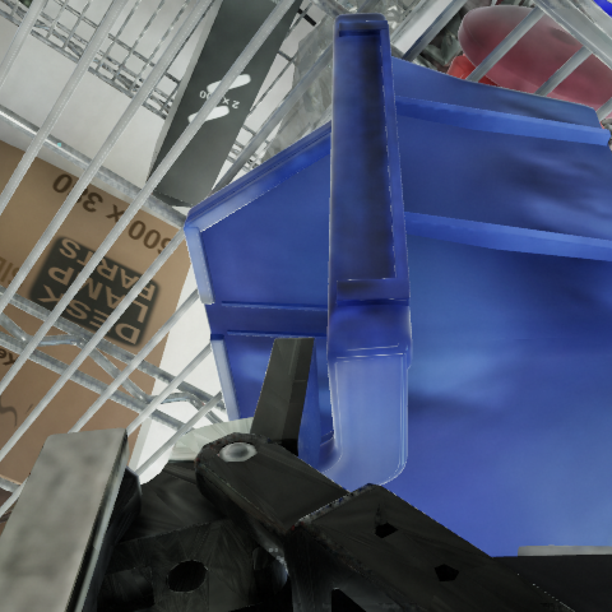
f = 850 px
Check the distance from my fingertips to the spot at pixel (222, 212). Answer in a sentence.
The separation between the fingertips and the spot at pixel (222, 212) measures 15.7 cm.
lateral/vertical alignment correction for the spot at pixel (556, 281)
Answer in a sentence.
Centering the claw on the spot at pixel (556, 281) means moving it 0.8 cm right and 0.6 cm up.
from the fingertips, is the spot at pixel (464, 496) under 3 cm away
no
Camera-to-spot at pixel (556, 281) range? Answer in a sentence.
In this image, the depth of the spot at pixel (556, 281) is roughly 19.1 cm.
